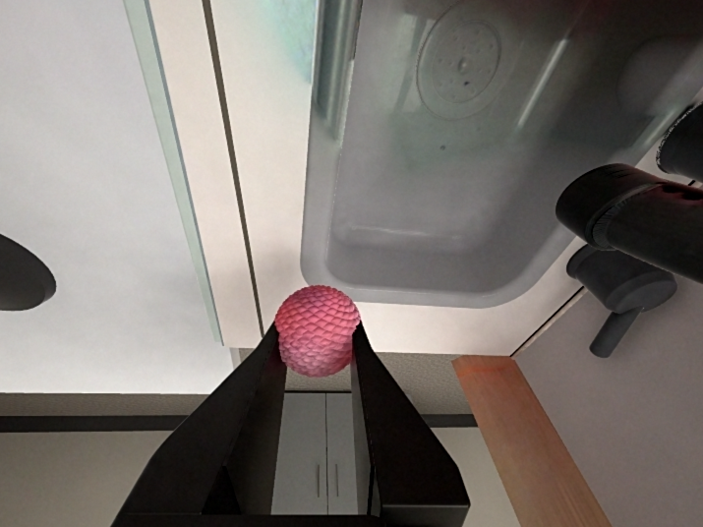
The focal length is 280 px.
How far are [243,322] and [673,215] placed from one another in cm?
23.6

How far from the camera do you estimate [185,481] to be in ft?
0.209

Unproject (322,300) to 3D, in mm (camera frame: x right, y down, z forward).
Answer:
(-12, 15, 114)

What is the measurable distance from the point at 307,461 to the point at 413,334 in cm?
167.5

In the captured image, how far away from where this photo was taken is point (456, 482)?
0.216 ft

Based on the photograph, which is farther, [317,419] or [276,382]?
[317,419]

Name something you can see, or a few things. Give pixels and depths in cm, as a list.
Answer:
- pink ball (305, 330): 10.7 cm

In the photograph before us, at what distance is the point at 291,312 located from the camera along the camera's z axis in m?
0.111

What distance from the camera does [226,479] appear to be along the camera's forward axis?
0.229 feet

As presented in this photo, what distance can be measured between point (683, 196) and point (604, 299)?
155 millimetres

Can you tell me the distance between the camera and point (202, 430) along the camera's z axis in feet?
0.245

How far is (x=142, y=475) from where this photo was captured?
2.56 inches

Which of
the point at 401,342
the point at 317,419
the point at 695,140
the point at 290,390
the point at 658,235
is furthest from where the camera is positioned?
the point at 290,390

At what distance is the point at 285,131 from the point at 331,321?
9.4 cm

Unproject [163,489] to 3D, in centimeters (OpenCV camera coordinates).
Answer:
(-4.4, 5.2, 6.2)

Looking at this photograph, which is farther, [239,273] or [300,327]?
[239,273]

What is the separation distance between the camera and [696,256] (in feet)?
0.209

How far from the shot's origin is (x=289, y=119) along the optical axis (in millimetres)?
131
